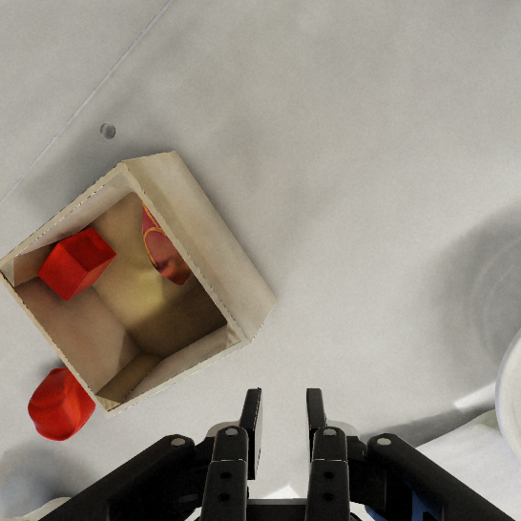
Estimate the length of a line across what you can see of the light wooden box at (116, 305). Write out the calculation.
Real size ≈ 14.7 cm
Edges: (56, 352), (224, 222)
Size in pixels = √((224 − 56)² + (352 − 222)²) = 212 px
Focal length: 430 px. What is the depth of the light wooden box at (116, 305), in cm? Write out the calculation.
Depth = focal length × real size ÷ size in pixels = 430 × 14.7 ÷ 212 = 29.8 cm
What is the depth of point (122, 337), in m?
0.35
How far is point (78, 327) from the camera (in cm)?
31.7
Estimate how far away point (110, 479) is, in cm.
13.1
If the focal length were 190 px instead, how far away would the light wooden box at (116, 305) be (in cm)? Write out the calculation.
Depth = focal length × real size ÷ size in pixels = 190 × 14.7 ÷ 212 = 13.2 cm
